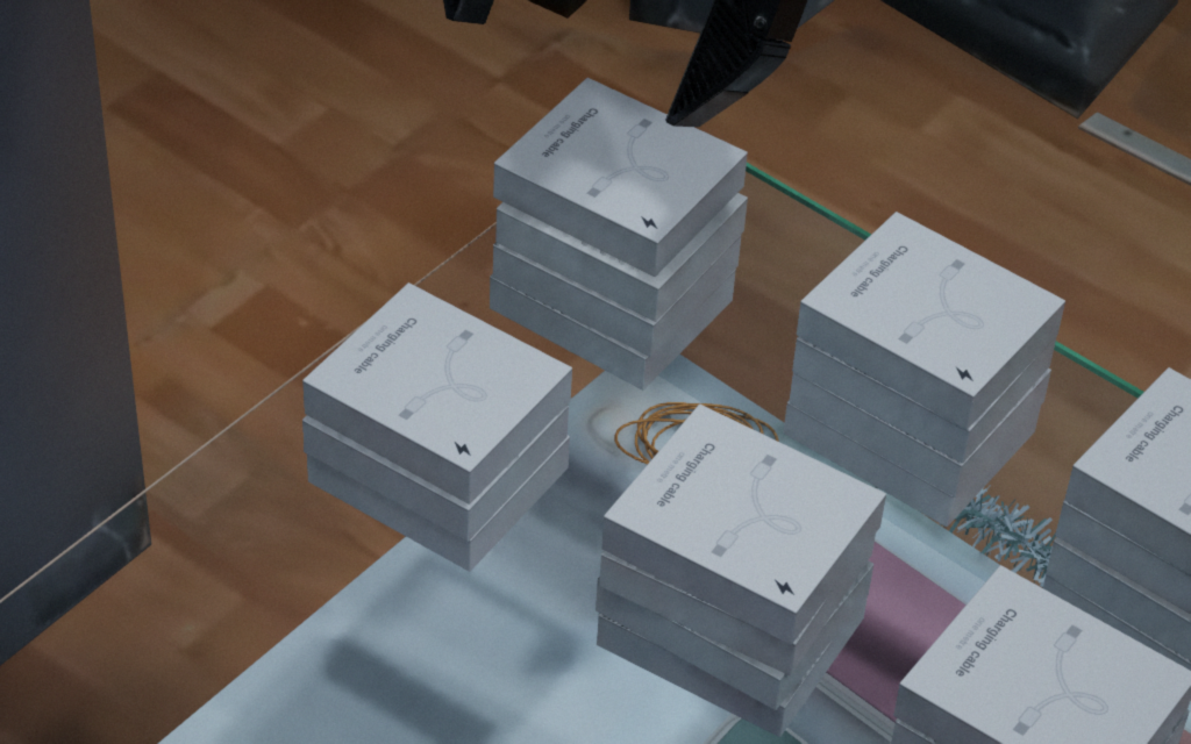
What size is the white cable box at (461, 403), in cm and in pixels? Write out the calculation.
Real size ≈ 8.3 cm
Edge pixels: (346, 340), (530, 441)
Size in the image = sqrt((530 - 346)^2 + (441 - 340)^2) = 210 px
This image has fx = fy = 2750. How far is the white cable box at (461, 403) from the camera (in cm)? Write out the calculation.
Depth = focal length * real size / size in the image = 2750 * 8.3 / 210 = 108.7 cm
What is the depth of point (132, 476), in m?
2.253
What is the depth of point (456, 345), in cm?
107.3
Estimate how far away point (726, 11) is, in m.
1.006
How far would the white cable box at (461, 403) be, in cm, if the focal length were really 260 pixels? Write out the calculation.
Depth = focal length * real size / size in the image = 260 * 8.3 / 210 = 10.3 cm
